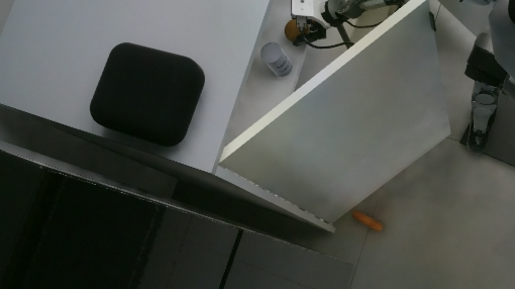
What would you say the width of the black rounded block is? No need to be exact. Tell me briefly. The black rounded block has a width of 0.2 m.
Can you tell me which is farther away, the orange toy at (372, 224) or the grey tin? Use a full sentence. Checking the orange toy at (372, 224) against the grey tin, the farther from the camera turns out to be the orange toy.
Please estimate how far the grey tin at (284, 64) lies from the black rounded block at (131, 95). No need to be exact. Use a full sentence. The grey tin at (284, 64) and the black rounded block at (131, 95) sit about 0.4 m from each other.
